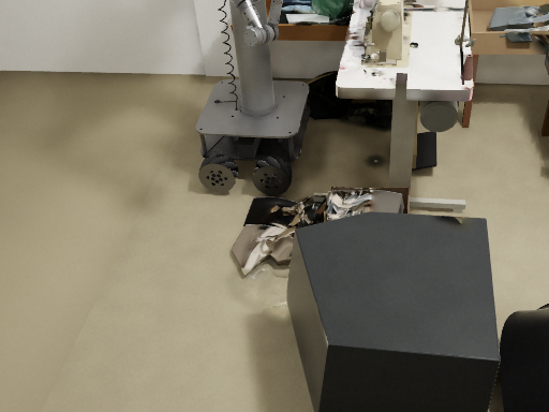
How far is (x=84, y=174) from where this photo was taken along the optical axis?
336.6 cm

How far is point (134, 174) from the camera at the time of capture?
10.933ft

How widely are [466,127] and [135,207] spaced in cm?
174.4

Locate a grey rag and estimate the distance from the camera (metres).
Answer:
[502, 24], 3.176 metres

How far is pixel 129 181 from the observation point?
3289 millimetres

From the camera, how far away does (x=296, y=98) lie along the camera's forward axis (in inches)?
125.86

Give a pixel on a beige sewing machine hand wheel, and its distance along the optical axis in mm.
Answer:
(390, 25), 2388 mm

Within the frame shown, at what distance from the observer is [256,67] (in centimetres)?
294.2

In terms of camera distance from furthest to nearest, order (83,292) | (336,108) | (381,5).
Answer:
1. (336,108)
2. (83,292)
3. (381,5)

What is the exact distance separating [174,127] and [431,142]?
4.600 feet

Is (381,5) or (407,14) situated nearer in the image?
(381,5)

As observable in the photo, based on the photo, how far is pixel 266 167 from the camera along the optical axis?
9.777ft

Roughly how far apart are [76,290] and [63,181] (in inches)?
31.01

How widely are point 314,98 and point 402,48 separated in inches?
40.55

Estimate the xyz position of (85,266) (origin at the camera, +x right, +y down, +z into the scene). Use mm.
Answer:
(-829, 265, 2856)

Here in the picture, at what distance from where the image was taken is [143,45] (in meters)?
3.984

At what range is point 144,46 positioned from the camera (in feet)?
13.083

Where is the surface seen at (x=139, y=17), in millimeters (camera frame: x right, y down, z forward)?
(-797, -1114, 3862)

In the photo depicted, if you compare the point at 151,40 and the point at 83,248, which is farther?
the point at 151,40
